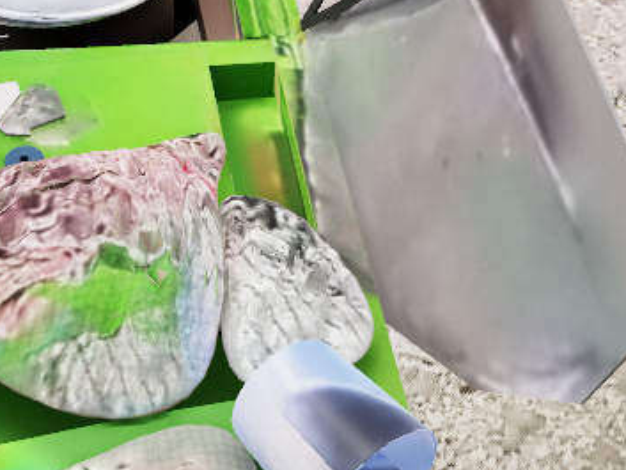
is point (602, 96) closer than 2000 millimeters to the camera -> Yes
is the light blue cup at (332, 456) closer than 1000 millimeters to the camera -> Yes
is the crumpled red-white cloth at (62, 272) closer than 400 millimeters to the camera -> No
